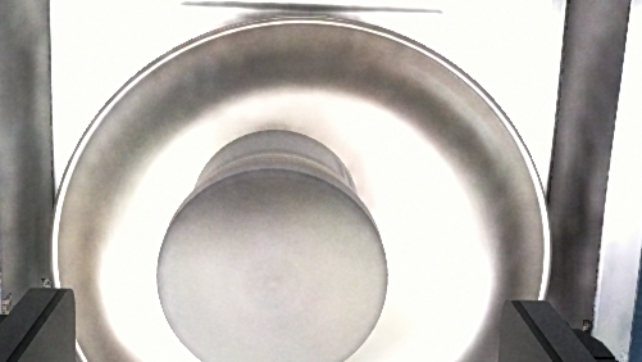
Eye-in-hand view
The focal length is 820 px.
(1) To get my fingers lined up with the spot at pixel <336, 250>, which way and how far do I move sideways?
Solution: 11 millimetres to the right or so.
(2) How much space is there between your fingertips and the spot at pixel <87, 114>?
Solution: About 109 millimetres.
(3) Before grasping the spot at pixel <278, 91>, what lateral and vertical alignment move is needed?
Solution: Needs 2 millimetres to the left and 33 millimetres up to point at the spot at pixel <278, 91>.
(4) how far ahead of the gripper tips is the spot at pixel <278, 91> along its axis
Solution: Roughly 87 millimetres ahead of the tips.
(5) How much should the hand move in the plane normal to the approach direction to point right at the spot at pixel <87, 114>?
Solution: To center the spot at pixel <87, 114> on the tool axis, the gripper moves 57 millimetres to the left and 26 millimetres up.
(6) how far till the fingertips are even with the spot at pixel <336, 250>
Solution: The spot at pixel <336, 250> is 38 millimetres ahead.
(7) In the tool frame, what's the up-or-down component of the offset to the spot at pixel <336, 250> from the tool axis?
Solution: Shift 3 millimetres up to line up.
